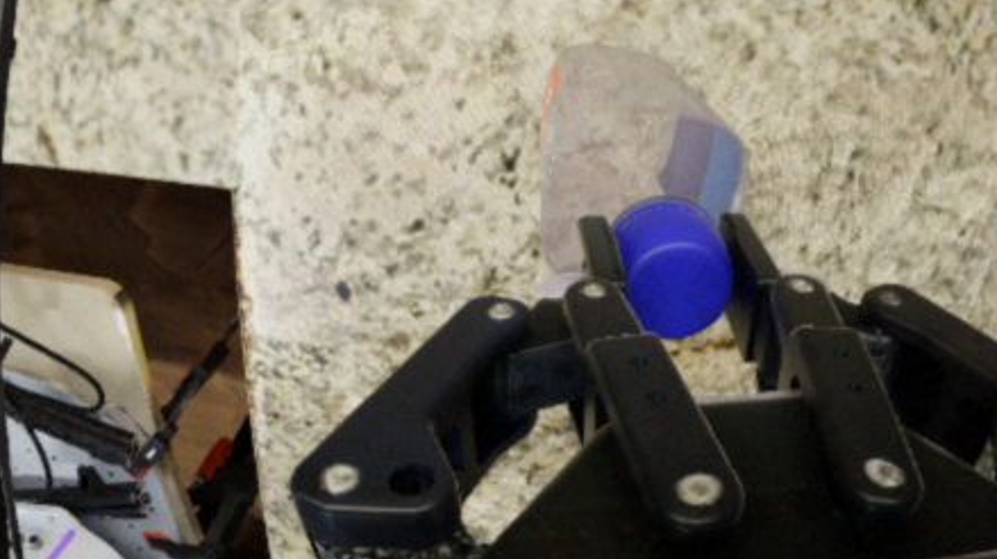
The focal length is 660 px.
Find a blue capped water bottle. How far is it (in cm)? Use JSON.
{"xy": [612, 114], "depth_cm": 17.9}
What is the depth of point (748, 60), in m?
0.315
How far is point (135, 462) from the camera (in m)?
0.510
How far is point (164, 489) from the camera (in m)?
0.562
